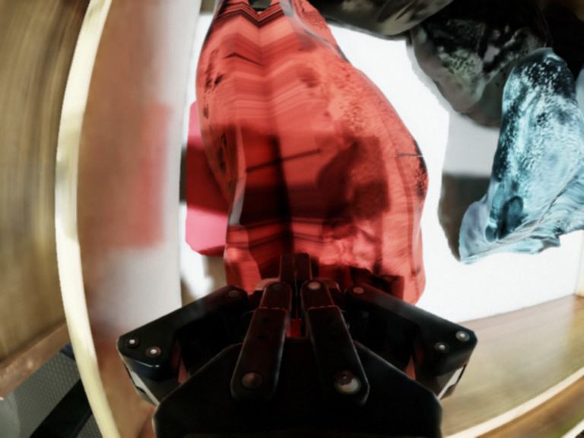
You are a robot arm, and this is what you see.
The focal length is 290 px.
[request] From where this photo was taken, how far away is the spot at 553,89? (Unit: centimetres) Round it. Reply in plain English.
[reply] Estimated at 13 cm.
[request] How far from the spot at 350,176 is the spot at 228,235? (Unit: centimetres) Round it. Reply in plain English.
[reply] Somewhere around 7 cm.
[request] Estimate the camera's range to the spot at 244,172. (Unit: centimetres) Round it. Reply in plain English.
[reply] Its depth is about 15 cm.
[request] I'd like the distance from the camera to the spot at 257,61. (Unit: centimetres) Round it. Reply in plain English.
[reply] Depth: 16 cm.
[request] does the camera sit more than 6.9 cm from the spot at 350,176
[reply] yes
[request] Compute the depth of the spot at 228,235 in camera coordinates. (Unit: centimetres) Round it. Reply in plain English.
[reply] I'd estimate 15 cm.
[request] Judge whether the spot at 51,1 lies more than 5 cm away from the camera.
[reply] yes
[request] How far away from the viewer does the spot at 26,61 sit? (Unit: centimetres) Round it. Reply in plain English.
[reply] The depth is 12 cm.
